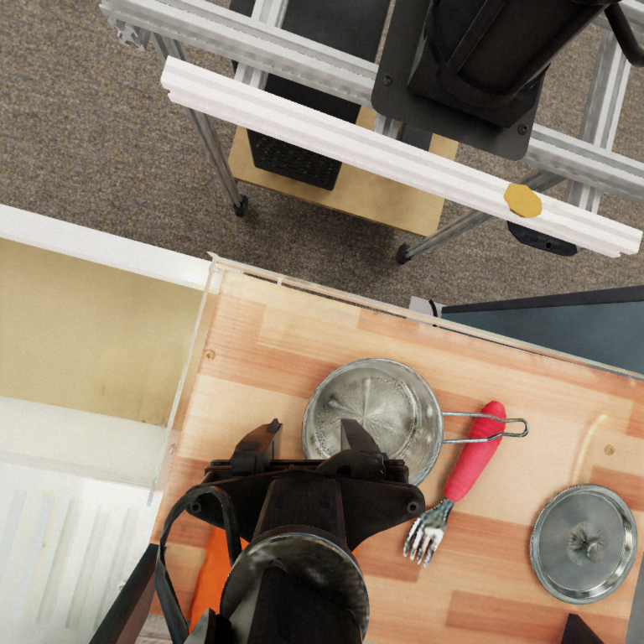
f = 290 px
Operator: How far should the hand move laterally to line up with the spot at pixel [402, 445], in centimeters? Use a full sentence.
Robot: The lateral offset of the spot at pixel [402, 445] from the gripper fingertips is 6.8 cm to the right.
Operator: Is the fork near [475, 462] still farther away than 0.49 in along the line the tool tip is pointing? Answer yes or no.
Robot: Yes
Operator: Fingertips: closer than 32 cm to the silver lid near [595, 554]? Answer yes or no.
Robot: Yes
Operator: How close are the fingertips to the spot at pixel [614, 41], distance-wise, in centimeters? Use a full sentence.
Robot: The separation between the fingertips and the spot at pixel [614, 41] measures 44.7 cm.
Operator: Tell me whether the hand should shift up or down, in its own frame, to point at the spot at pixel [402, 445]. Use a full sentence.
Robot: In gripper coordinates, the vertical direction toward the spot at pixel [402, 445] is down.
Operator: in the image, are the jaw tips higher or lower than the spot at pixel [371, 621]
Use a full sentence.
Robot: The jaw tips are higher in the image.
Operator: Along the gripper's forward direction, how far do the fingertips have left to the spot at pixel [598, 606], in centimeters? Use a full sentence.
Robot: In the pointing direction, the distance still to close between the jaws and the spot at pixel [598, 606] is 5.4 cm.
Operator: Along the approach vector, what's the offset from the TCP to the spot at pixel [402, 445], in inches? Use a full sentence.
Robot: To be level with the spot at pixel [402, 445], the gripper must still advance 1.4 in.
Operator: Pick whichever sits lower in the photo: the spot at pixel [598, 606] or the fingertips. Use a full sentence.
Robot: The spot at pixel [598, 606] is lower in the photo.
